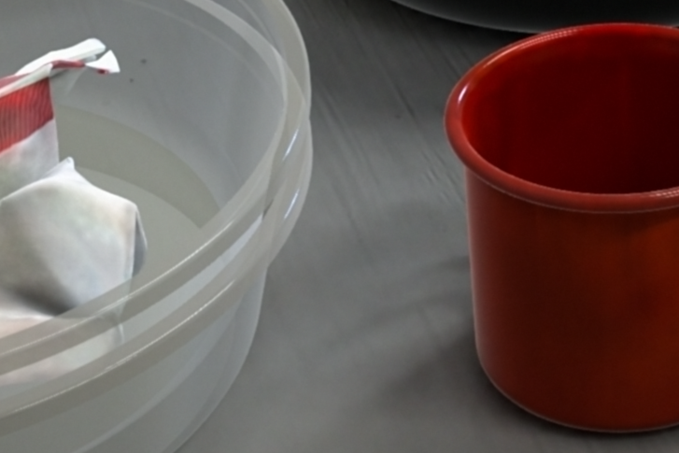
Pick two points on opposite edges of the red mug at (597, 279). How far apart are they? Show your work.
True size ≈ 11.4 cm
Edges: (580, 428), (628, 23)
Size in pixels = sqrt((628 - 580)^2 + (428 - 23)^2) = 408 px
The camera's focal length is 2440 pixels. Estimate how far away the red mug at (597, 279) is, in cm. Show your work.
Distance from the camera = focal length * true size / size in pixels = 2440 * 11.4 / 408 = 68.2 cm
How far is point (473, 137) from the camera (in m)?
0.665
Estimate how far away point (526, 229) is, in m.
0.629
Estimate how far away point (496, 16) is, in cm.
82.8
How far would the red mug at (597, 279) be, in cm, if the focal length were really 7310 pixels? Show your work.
Distance from the camera = focal length * true size / size in pixels = 7310 * 11.4 / 408 = 204.2 cm
